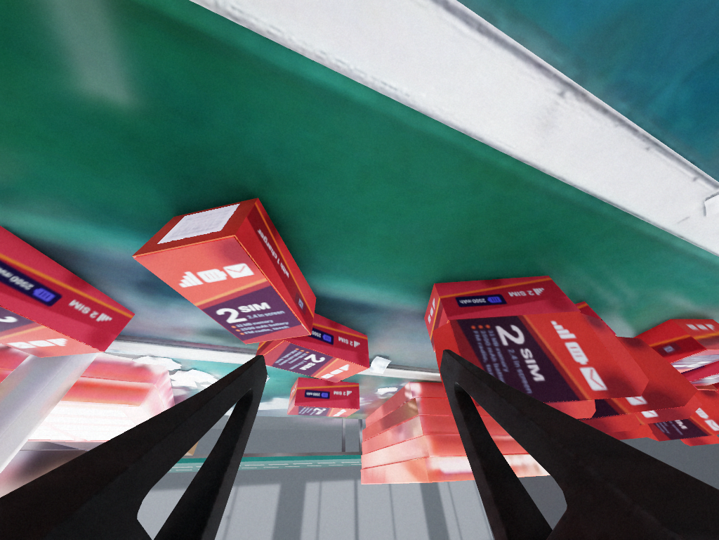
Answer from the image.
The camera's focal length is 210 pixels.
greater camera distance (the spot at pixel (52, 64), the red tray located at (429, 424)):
the red tray located at (429, 424)
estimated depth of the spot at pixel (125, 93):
0.129 m
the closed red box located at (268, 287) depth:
0.180 m
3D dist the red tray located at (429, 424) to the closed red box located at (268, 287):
0.469 m
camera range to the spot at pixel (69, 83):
0.125 m
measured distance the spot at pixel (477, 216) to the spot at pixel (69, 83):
0.298 m
